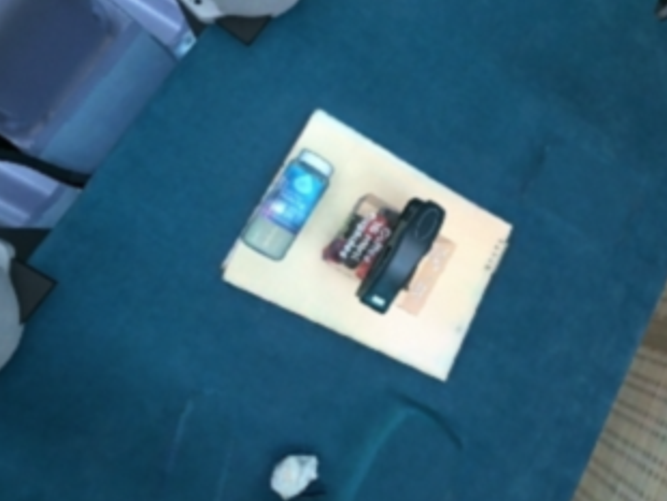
Query: Tell me how long the clear plastic bottle at (282, 224) is, end to end.
Result: 10.6 centimeters.
Query: What's the camera's distance to the clear plastic bottle at (282, 224)?
Result: 40.0 centimeters.
Query: need width of the clear plastic bottle at (282, 224)
Result: 4.8 centimeters.
